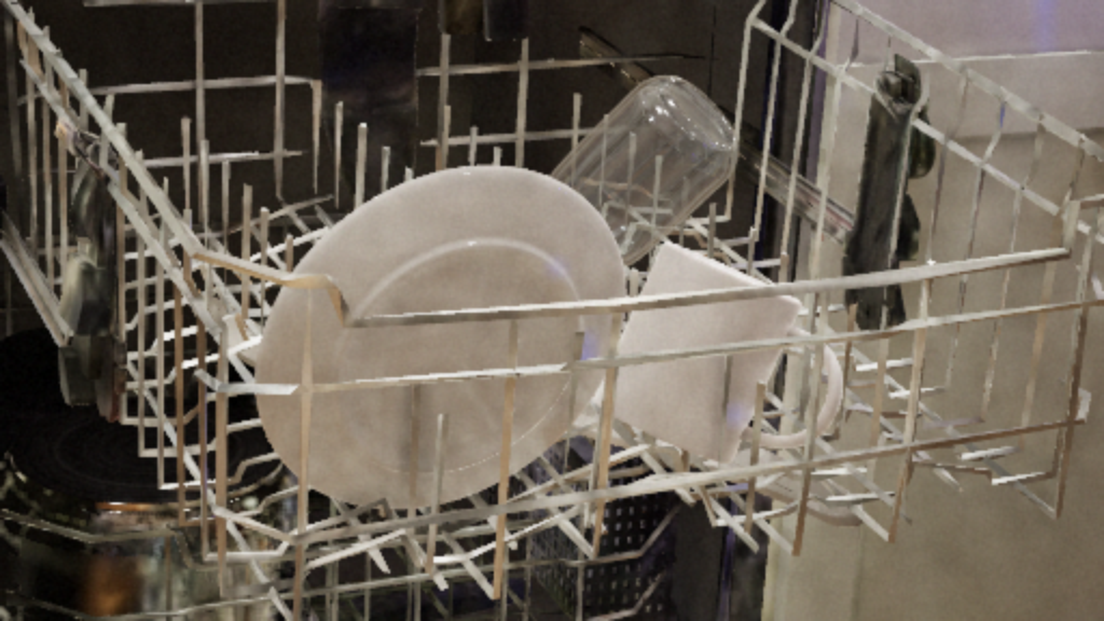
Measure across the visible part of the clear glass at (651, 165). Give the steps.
Actual size ≈ 7.5 cm
Opposite edges: (606, 117), (693, 210)
Apparent size = √((693 − 606)² + (210 − 117)²) = 127 px
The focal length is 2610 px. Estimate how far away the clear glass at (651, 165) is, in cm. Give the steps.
Distance from the camera = focal length × actual size / apparent size = 2610 × 7.5 / 127 = 154.1 cm
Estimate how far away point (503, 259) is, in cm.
128.4
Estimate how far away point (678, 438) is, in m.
1.38
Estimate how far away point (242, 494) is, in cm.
180.8
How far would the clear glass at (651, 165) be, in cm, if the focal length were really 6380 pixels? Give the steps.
Distance from the camera = focal length × actual size / apparent size = 6380 × 7.5 / 127 = 376.8 cm
